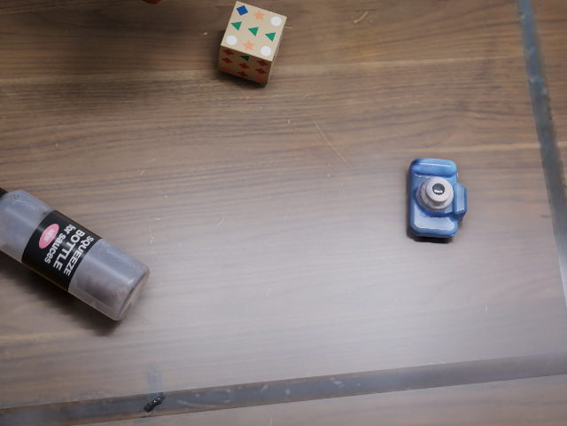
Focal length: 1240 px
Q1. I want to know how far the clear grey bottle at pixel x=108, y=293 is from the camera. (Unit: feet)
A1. The camera is 3.9 ft from the clear grey bottle at pixel x=108, y=293.

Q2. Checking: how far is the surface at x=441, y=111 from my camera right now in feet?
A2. Maybe 4.5 ft.

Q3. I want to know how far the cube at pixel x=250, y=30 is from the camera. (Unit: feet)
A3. 4.3 ft, roughly.

